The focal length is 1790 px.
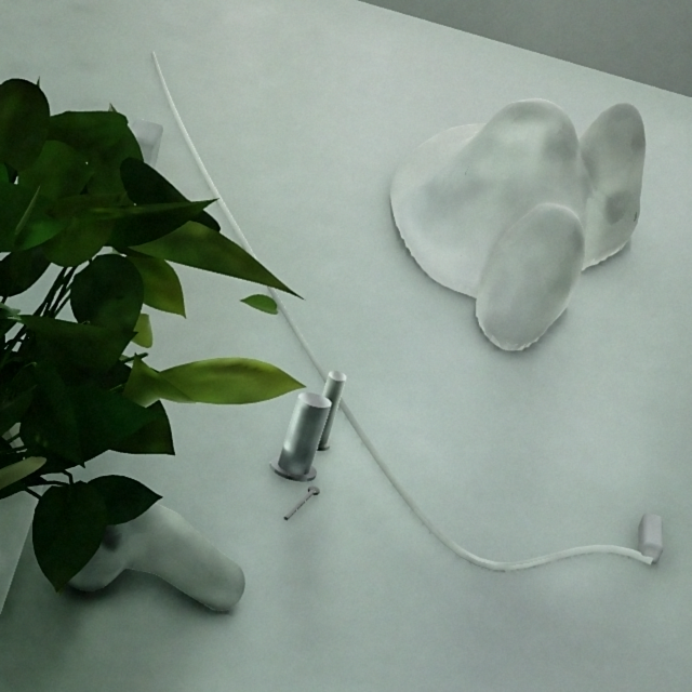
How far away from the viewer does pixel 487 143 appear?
63.94 inches

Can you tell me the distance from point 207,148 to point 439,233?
26.2 centimetres

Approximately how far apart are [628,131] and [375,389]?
425 mm

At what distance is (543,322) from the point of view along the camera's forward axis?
1.542 m

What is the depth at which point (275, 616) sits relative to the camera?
119.3cm

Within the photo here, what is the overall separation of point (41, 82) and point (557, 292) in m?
0.567

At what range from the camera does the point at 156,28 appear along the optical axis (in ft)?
6.308

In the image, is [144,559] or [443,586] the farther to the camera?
[443,586]

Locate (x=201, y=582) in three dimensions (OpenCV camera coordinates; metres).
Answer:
(-0.094, 0.154, 1.168)

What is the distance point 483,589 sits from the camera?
126.9cm

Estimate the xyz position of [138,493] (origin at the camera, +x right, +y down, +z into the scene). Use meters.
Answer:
(-0.119, 0.085, 1.026)

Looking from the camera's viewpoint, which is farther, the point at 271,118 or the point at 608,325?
the point at 271,118

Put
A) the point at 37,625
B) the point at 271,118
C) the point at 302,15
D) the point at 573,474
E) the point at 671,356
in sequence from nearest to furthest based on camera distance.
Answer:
the point at 37,625, the point at 573,474, the point at 671,356, the point at 271,118, the point at 302,15

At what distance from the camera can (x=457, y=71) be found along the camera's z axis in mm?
2019

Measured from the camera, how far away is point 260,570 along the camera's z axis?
4.031 feet

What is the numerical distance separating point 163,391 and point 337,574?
32.0 cm

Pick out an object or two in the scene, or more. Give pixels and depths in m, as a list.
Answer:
- green plant [55, 194]: 1.026 m
- metal pin [306, 447]: 1.307 m
- plug [647, 545]: 1.333 m

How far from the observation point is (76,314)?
1.045 meters
